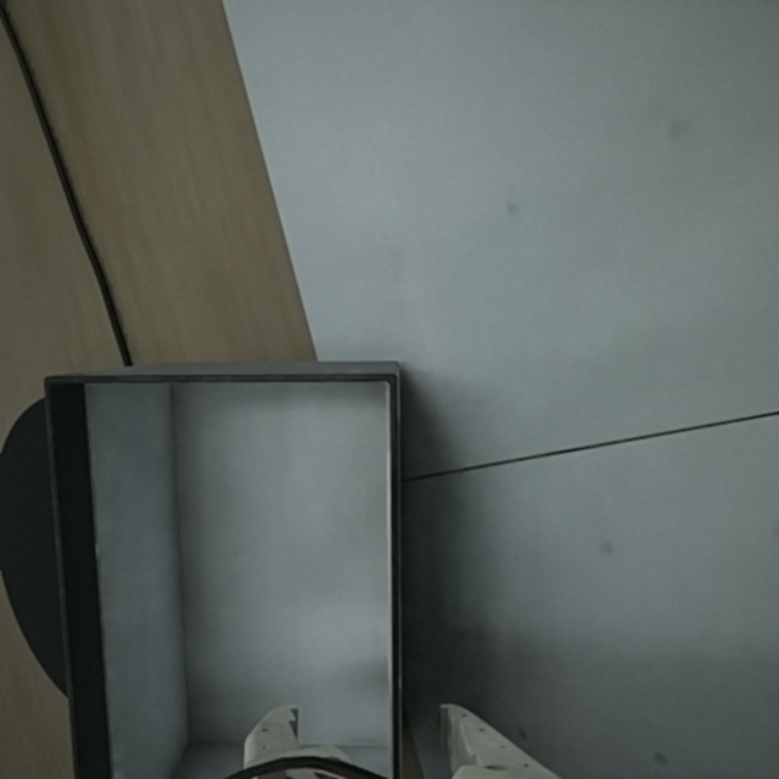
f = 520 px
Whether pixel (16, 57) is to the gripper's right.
No
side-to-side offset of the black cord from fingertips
13.7 cm to the left
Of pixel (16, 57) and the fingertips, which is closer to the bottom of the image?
The fingertips
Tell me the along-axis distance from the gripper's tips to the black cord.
7.4 cm
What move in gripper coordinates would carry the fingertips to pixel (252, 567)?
4.9 cm to the left / 3.9 cm up / 2.3 cm forward
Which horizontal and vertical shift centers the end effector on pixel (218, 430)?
5.9 cm to the left / 8.8 cm up
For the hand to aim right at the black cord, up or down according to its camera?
Up
